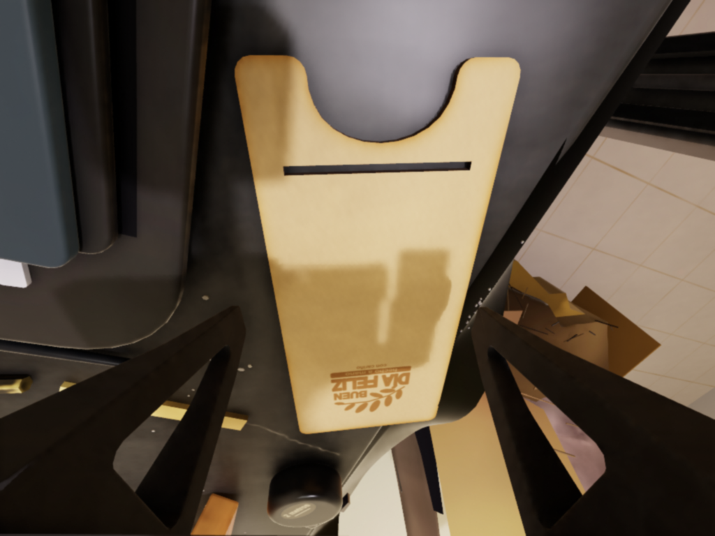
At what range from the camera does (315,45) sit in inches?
3.37

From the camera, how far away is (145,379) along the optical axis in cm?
6.5

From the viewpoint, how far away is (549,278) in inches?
44.32

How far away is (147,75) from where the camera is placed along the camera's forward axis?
7.0 cm

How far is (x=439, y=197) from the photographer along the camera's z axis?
0.361 feet

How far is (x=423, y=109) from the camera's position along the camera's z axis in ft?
0.319

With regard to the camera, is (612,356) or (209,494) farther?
(612,356)

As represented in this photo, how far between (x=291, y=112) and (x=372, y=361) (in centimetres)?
11.7

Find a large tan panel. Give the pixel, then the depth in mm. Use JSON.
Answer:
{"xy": [400, 303], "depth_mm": 136}

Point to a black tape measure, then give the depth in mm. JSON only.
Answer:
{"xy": [319, 488], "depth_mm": 193}

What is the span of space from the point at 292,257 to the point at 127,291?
0.180 ft

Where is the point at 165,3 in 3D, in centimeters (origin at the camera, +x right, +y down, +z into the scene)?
(-4.0, -5.6, 6.4)

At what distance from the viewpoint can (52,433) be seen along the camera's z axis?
4.9 cm

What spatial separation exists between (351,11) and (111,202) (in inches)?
3.21

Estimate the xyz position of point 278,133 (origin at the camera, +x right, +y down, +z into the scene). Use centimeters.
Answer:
(-2.4, -4.1, 9.3)

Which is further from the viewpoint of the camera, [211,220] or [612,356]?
[612,356]

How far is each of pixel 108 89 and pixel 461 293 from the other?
0.133 m

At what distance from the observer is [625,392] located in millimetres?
61
